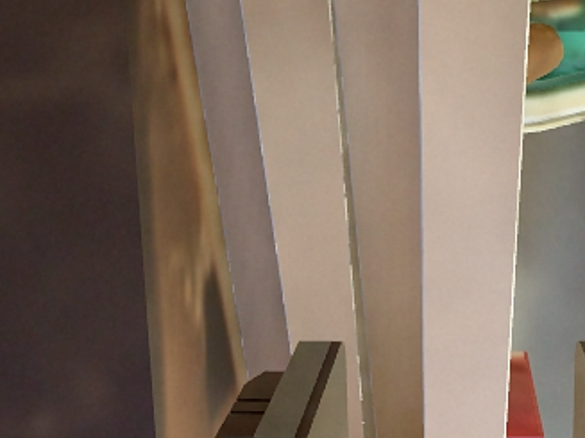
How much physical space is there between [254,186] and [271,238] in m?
0.015

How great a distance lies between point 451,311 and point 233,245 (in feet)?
0.250

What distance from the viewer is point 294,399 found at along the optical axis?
0.432ft

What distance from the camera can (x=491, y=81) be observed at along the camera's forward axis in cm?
13.8

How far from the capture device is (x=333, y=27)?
0.170m

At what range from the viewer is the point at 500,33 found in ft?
0.439

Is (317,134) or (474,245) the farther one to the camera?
(317,134)

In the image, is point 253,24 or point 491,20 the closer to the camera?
point 491,20

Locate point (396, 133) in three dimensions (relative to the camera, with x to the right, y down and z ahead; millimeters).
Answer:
(20, -17, 190)

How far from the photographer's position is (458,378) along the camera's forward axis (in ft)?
0.571

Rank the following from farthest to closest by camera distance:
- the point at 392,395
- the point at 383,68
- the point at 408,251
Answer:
the point at 392,395 > the point at 408,251 > the point at 383,68

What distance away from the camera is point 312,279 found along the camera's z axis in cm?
20.9

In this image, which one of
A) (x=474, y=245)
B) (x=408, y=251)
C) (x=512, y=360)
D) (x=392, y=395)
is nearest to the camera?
(x=474, y=245)

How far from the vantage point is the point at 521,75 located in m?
0.137

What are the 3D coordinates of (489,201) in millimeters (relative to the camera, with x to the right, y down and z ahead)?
(30, -3, 151)

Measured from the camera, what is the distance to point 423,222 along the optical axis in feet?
0.508

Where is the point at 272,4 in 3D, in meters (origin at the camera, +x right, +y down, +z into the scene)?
(-0.003, -0.036, 0.167)

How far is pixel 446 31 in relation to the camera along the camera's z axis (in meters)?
0.135

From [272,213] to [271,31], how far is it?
42 millimetres

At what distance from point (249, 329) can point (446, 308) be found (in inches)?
3.50

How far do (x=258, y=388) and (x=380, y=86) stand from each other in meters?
0.064

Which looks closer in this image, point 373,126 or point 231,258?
point 373,126
